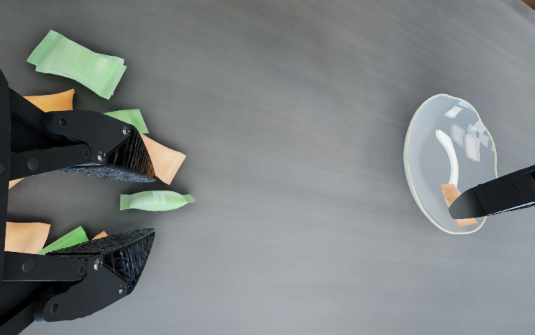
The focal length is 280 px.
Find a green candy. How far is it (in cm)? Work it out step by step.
Pixel: (136, 201)
Endpoints: (120, 200), (195, 200)
Span in the image = 195 - 120 = 75 px
True span: about 4.8 cm
Distance = focal length * true span / span in the image = 280 * 4.8 / 75 = 17.9 cm
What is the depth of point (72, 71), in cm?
17.4
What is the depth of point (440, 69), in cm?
35.8
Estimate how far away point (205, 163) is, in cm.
22.2
